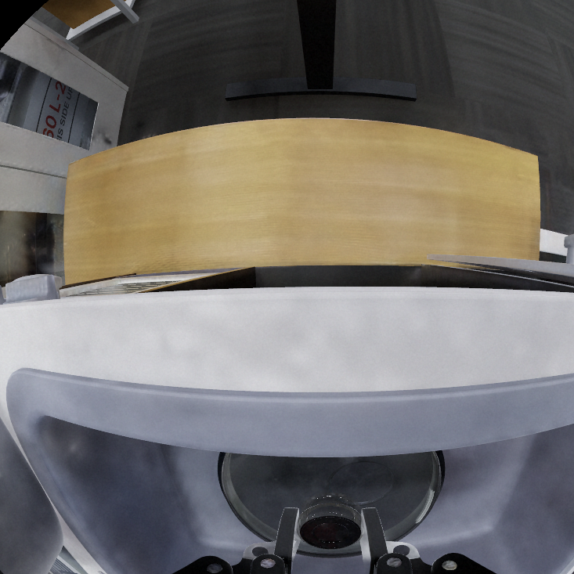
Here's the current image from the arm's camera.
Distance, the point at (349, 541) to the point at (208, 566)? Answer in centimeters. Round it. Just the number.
7

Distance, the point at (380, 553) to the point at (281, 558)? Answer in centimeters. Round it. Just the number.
4

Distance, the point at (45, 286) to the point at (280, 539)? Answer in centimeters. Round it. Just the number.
17

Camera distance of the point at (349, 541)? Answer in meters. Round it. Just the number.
0.09

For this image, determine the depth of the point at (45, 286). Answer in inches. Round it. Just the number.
5

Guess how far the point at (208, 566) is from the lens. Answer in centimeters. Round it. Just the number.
6

